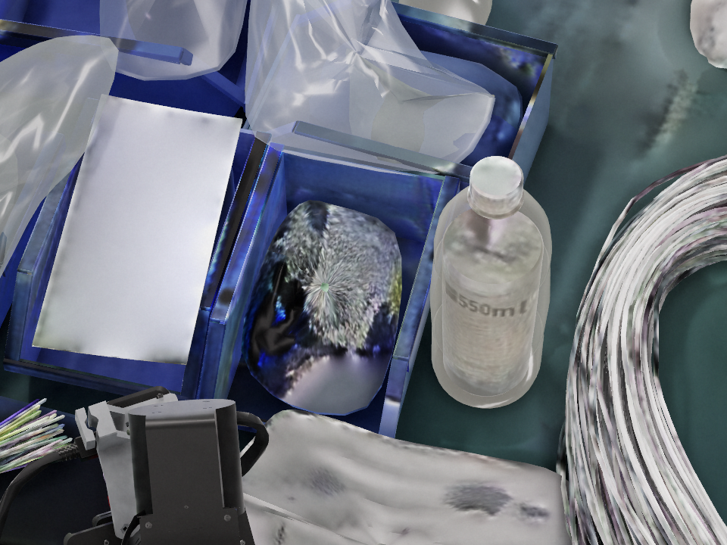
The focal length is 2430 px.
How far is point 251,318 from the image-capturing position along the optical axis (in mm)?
1533

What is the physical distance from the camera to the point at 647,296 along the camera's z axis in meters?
1.548

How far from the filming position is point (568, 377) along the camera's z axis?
1.529m

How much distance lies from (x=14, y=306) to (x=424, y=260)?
0.843ft

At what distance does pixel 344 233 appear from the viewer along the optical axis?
1.562m

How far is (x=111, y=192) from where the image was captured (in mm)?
1549

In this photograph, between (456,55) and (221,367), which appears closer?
(221,367)

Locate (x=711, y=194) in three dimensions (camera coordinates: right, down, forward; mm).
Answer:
(227, -51, 1586)

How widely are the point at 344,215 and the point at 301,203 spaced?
0.161ft

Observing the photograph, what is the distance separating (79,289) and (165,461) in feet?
1.024

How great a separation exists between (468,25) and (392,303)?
0.207m

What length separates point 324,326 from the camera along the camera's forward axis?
1.521m

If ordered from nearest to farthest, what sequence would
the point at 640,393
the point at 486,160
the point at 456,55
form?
the point at 486,160 → the point at 640,393 → the point at 456,55

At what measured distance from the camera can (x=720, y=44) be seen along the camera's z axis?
170.9 cm

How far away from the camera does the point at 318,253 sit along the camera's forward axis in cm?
155.3

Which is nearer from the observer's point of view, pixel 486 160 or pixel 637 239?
pixel 486 160

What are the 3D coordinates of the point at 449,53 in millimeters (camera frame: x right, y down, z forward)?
(58, -148, 1646)

